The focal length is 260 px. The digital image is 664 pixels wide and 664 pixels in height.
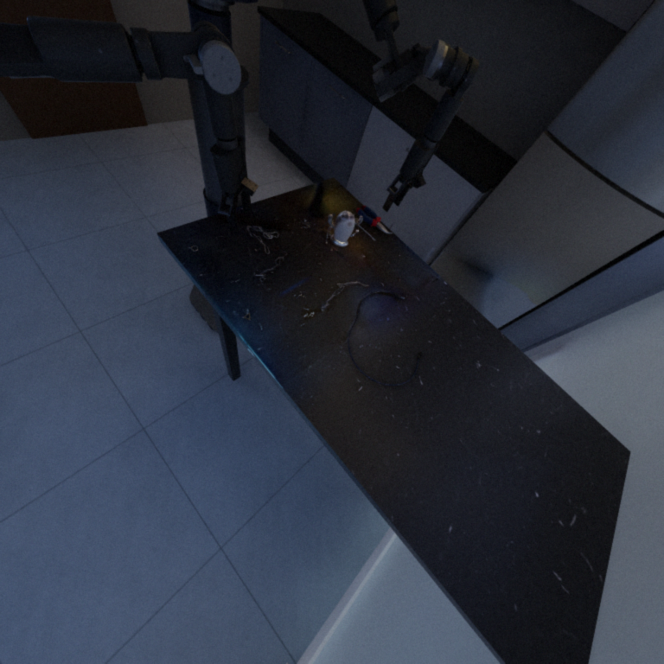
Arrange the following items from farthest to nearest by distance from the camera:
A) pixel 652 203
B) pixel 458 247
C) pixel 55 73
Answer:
pixel 458 247
pixel 652 203
pixel 55 73

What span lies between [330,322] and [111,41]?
23.17 inches

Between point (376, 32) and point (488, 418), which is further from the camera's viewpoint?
point (376, 32)

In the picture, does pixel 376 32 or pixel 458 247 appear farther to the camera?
pixel 458 247

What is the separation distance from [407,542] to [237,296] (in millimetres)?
665

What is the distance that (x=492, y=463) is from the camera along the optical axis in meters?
0.644

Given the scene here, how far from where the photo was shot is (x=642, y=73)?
0.913m

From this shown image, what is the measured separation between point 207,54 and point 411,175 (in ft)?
1.783

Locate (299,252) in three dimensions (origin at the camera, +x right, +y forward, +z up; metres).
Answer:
(-0.099, 0.803, 0.243)

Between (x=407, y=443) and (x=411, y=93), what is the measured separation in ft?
7.731

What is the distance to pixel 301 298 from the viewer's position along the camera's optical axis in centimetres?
72.6

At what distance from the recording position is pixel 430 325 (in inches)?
31.60

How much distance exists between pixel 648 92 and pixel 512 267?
750 millimetres

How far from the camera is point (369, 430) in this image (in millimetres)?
604

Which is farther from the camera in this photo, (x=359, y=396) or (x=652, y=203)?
(x=652, y=203)

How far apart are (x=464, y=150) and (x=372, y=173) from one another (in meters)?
0.620

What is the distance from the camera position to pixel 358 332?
72.2 centimetres

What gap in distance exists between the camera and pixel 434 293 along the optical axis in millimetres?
874

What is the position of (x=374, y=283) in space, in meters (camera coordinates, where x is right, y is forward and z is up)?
(0.135, 0.826, 0.154)

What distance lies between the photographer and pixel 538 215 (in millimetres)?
1297

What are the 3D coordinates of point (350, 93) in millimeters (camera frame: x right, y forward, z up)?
(125, 1763, 1604)

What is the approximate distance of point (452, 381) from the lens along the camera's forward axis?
72.7cm

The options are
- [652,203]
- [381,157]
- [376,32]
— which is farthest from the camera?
[381,157]
